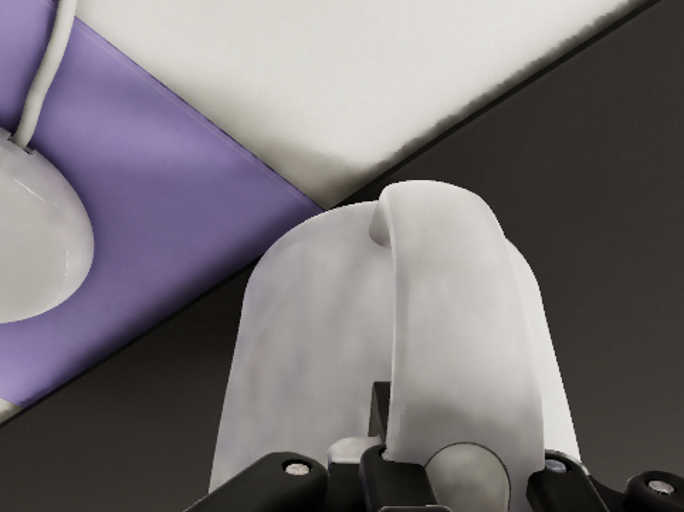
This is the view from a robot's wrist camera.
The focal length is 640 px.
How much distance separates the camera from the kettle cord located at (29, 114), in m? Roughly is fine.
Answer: 0.28 meters
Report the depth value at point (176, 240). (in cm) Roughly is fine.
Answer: 34 centimeters
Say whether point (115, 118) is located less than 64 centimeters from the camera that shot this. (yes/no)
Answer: yes
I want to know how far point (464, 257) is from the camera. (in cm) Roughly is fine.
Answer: 14 centimeters
